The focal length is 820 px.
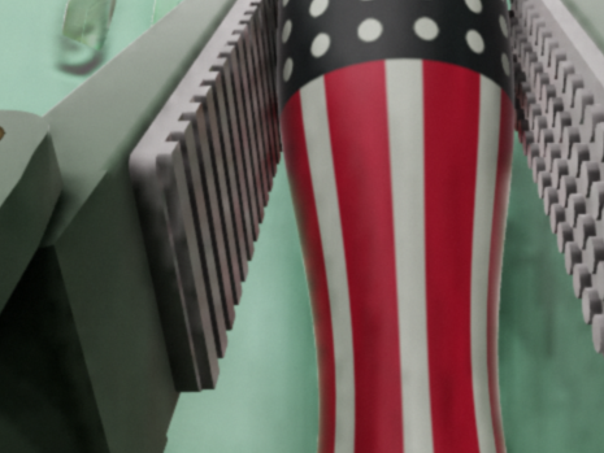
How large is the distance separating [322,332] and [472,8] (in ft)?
0.145

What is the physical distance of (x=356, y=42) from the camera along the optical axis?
0.098 meters

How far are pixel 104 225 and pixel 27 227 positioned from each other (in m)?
0.010

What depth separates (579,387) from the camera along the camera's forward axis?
0.122 metres

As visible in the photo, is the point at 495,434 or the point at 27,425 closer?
the point at 27,425

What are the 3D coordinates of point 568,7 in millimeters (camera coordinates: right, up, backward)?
(29, 24, -86)

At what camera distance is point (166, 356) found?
0.067 metres

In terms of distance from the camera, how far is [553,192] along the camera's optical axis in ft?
0.283

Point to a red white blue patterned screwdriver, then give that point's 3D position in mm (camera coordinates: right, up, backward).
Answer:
[405,65], at (12, 19, -96)

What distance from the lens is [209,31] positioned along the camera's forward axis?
0.087 meters

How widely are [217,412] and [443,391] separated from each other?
0.052 metres

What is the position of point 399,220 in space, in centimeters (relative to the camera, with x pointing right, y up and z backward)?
(1.1, 0.1, -9.1)

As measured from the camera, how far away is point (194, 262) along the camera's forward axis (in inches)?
2.56

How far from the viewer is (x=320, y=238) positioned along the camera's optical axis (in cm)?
9.7

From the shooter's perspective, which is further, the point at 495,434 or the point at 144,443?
the point at 495,434

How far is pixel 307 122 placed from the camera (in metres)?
0.100

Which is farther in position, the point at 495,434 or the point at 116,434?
the point at 495,434
